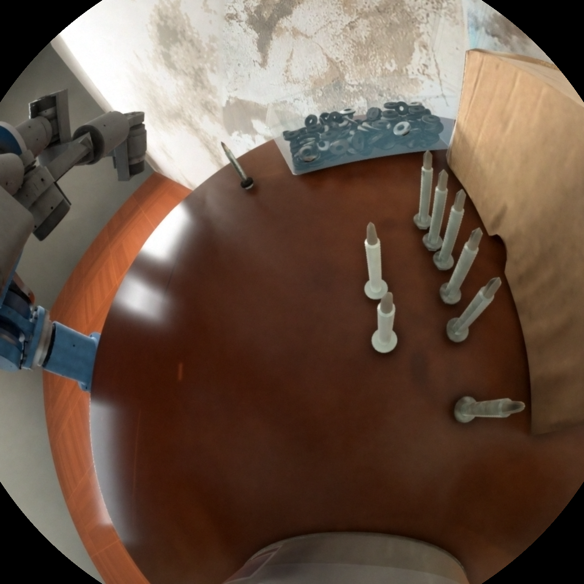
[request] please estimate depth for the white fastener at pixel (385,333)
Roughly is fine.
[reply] 0.09 m.
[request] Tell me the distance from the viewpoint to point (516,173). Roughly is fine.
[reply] 0.07 m.
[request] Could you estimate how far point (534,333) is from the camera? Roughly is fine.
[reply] 0.07 m.
